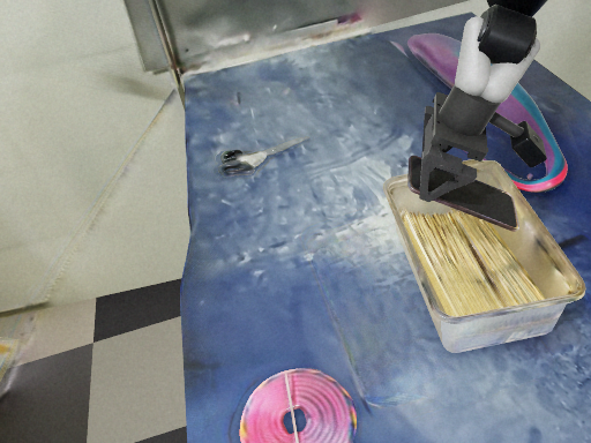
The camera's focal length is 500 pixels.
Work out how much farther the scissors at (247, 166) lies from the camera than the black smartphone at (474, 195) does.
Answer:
37.3 centimetres.
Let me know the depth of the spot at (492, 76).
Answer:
55.6 centimetres.
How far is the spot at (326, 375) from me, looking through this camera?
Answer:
68.2 centimetres.
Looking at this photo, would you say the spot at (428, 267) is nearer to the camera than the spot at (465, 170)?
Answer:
No.
